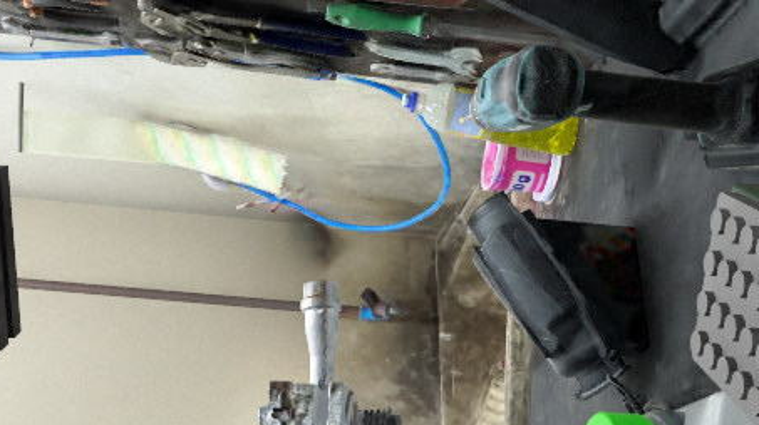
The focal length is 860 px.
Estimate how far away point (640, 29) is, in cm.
72.8
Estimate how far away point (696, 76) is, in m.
0.731
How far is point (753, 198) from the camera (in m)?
0.099
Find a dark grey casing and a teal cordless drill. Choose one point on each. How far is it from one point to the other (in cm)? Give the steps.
Dark grey casing: at (593, 285), depth ~ 79.7 cm
Teal cordless drill: at (550, 79), depth ~ 52.8 cm
Gap in the image plane ~ 17.1 cm
Depth gap = 79.7 - 52.8 = 26.9 cm
Distance = sqrt(gap in the image plane**2 + depth gap**2) = sqrt(17.1**2 + 26.9**2) = 31.9 cm
